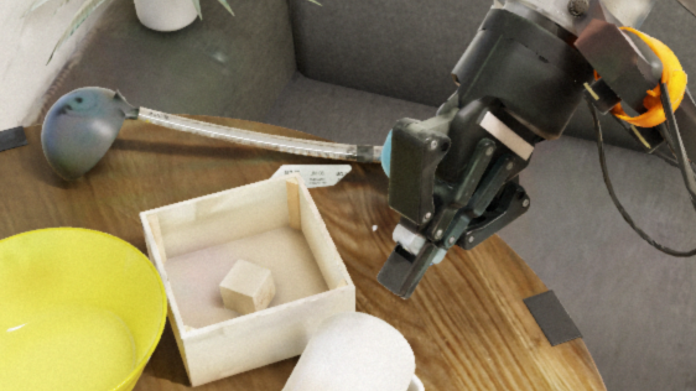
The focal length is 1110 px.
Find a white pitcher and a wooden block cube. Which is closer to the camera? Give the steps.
White pitcher: pixel (332, 374), depth ≈ 74.4 cm
Wooden block cube: pixel (250, 292), depth ≈ 84.8 cm
Comparison: 74.4 < 84.8
Closer: white pitcher
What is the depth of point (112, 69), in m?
1.79
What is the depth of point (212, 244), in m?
0.92
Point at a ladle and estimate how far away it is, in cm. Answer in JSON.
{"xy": [76, 126], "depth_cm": 92.6}
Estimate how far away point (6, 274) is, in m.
0.84
